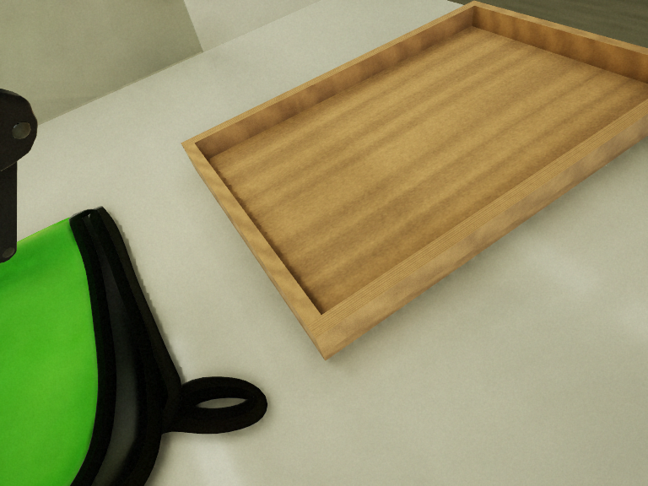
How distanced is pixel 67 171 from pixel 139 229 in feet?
0.402

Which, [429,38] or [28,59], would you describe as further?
[28,59]

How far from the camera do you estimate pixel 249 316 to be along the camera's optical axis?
20.1 cm

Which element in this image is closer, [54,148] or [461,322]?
[461,322]

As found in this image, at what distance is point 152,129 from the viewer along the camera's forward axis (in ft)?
1.123

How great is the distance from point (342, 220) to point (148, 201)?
15.2 centimetres

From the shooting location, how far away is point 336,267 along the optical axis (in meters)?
0.202

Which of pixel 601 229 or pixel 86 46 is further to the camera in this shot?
pixel 86 46

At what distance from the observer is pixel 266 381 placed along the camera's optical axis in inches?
6.99

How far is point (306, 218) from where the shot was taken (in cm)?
22.9

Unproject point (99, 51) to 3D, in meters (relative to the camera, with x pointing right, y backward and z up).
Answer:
(-0.228, -0.382, 0.195)

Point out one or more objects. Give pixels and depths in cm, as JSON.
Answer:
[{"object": "wooden tray wall", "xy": [514, 23], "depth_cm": 31.1}]

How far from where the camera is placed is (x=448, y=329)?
7.03 inches

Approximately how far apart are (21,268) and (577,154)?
34.3 cm

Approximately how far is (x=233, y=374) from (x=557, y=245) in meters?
0.179

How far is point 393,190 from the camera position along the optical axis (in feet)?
0.759

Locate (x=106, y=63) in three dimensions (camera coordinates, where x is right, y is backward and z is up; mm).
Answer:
(-227, -391, 187)

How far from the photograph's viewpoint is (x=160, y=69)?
42.2cm
